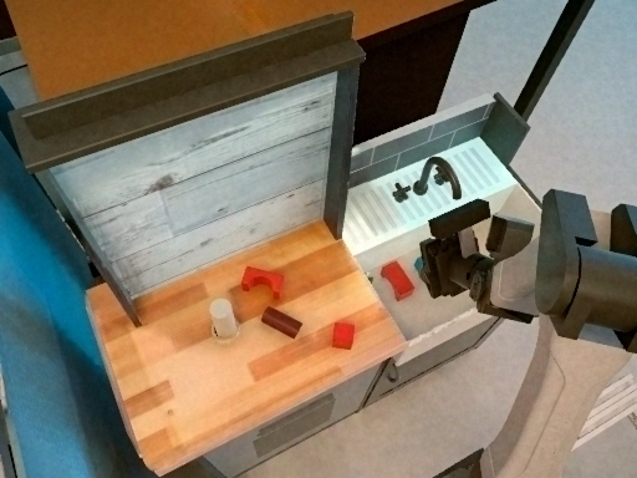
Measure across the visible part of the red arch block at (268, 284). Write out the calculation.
True size ~ 6.3 cm
Endpoints: (242, 277), (283, 288)
Size in the image = sqrt((283 - 242)**2 + (288 - 277)**2) = 42 px
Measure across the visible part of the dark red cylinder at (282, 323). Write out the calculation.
True size ~ 5.7 cm
Endpoints: (263, 313), (298, 331)
Size in the image = sqrt((298 - 263)**2 + (331 - 313)**2) = 39 px
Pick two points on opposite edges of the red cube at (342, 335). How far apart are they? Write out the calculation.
True size ~ 3.6 cm
Endpoints: (341, 348), (345, 323)
Size in the image = sqrt((345 - 341)**2 + (348 - 323)**2) = 25 px
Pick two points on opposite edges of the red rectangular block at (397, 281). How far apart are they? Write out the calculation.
True size ~ 6.5 cm
Endpoints: (387, 265), (407, 297)
Size in the image = sqrt((407 - 387)**2 + (297 - 265)**2) = 38 px
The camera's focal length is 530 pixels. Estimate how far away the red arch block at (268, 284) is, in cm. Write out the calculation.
Distance from the camera = focal length * true size / size in the image = 530 * 6.3 / 42 = 79.5 cm
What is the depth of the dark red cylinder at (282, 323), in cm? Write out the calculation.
Distance from the camera = focal length * true size / size in the image = 530 * 5.7 / 39 = 77.5 cm
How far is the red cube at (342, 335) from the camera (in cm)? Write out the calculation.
Distance from the camera = focal length * true size / size in the image = 530 * 3.6 / 25 = 76.3 cm
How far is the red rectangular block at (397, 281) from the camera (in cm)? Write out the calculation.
Distance from the camera = focal length * true size / size in the image = 530 * 6.5 / 38 = 90.7 cm
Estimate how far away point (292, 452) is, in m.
1.211
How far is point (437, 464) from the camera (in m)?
1.213
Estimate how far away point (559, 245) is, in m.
0.434
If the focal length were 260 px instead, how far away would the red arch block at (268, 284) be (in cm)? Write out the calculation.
Distance from the camera = focal length * true size / size in the image = 260 * 6.3 / 42 = 39.0 cm
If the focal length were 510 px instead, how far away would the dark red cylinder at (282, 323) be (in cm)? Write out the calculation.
Distance from the camera = focal length * true size / size in the image = 510 * 5.7 / 39 = 74.5 cm
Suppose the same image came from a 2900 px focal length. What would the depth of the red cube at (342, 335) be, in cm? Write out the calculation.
Distance from the camera = focal length * true size / size in the image = 2900 * 3.6 / 25 = 417.6 cm
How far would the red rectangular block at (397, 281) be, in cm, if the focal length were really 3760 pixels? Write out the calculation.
Distance from the camera = focal length * true size / size in the image = 3760 * 6.5 / 38 = 643.2 cm
